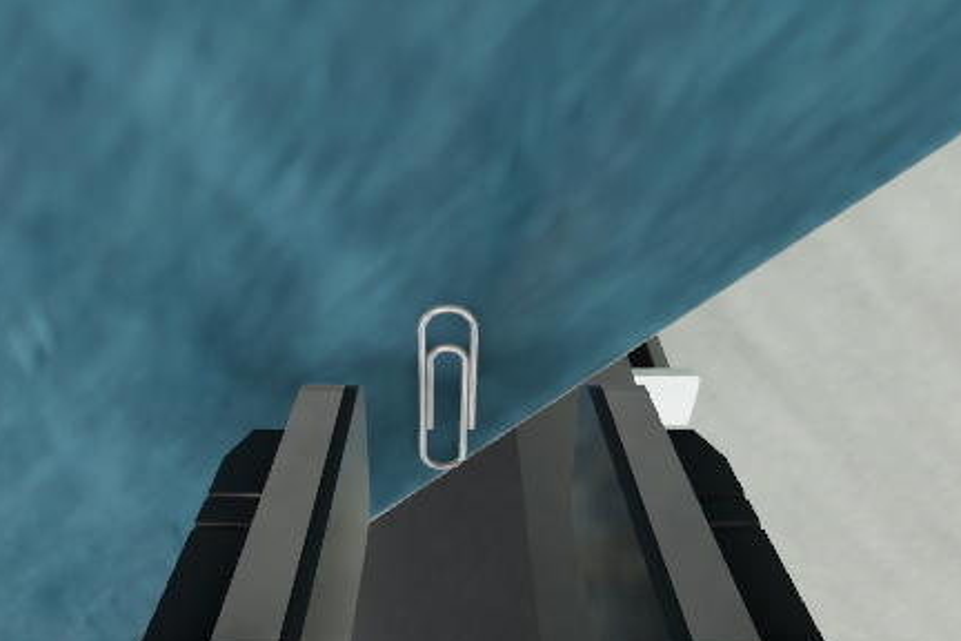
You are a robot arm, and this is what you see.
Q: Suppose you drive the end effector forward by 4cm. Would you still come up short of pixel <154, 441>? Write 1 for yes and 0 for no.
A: 0
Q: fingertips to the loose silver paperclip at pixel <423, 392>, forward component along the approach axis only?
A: 15mm.
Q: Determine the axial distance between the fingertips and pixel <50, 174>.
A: 12mm.
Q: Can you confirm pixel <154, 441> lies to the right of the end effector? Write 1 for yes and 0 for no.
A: 0
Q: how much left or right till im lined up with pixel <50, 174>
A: Left 47mm.
